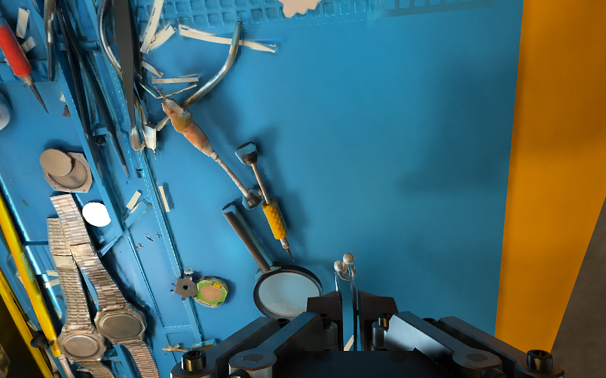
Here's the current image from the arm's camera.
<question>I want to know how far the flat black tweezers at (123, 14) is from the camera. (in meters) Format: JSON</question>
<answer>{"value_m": 0.267}</answer>
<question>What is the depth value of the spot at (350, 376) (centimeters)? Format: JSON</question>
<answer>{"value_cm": 12.1}</answer>
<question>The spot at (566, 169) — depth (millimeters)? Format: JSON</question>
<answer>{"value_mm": 316}</answer>
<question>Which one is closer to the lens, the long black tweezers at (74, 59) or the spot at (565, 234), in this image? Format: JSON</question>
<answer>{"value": "long black tweezers at (74, 59)"}</answer>
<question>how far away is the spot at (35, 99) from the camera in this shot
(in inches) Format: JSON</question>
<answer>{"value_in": 11.9}</answer>
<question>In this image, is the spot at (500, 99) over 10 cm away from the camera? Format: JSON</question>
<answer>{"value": true}</answer>
